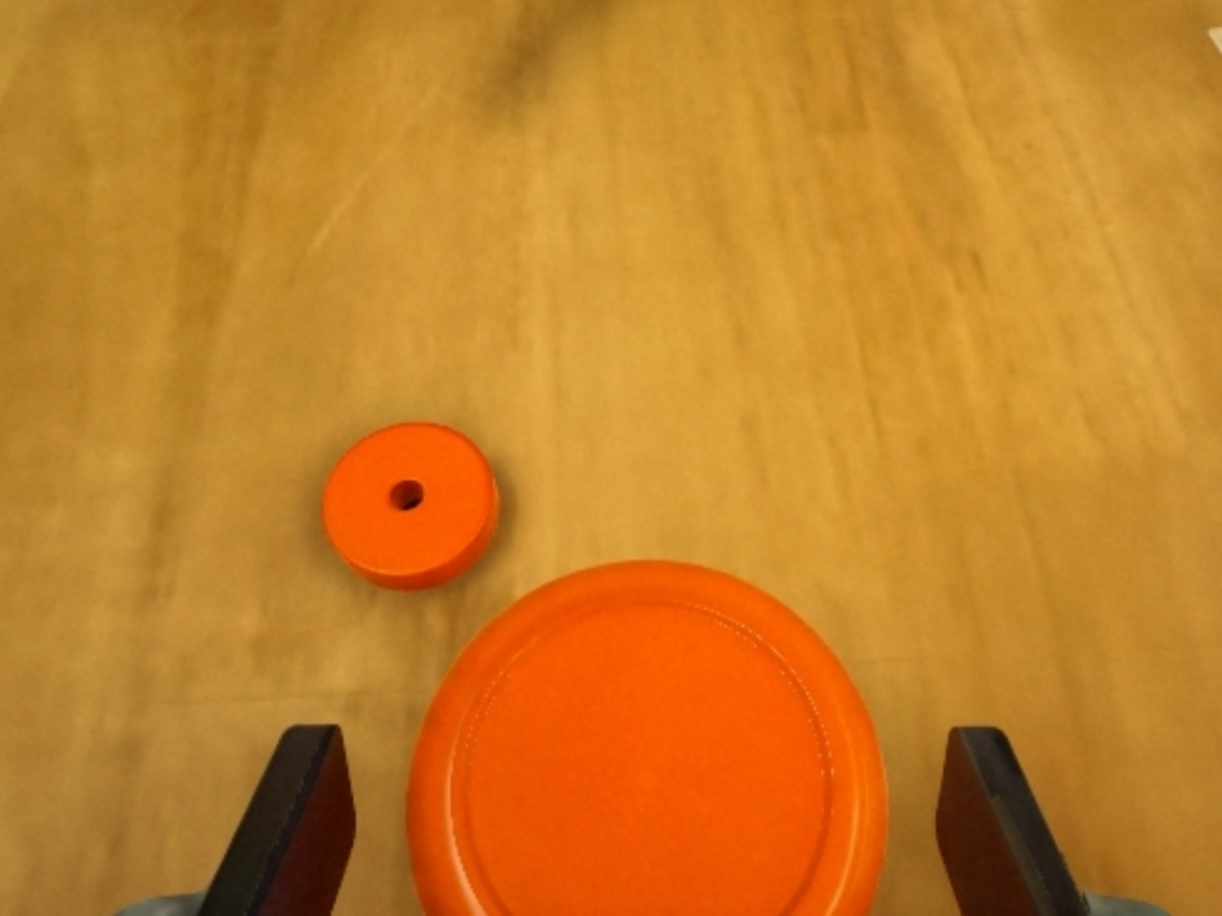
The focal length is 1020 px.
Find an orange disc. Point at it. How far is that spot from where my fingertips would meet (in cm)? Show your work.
Where the fingertips would meet: at (646, 707), depth ≈ 15.8 cm
Orange disc: at (377, 461), depth ≈ 22.3 cm
Ahead = object depth - fingertip depth = 22.3 - 15.8 = 6.5 cm
Right of the fingertips ≈ -6.0 cm
Down from the fingertips ≈ -3.5 cm
Total distance = √(ahead² + right² + down²) = √(6.5² + (-6.0)² + (-3.5)²) = 9.5 cm
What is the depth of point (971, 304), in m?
0.257
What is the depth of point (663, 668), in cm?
12.5
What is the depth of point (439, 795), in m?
0.117
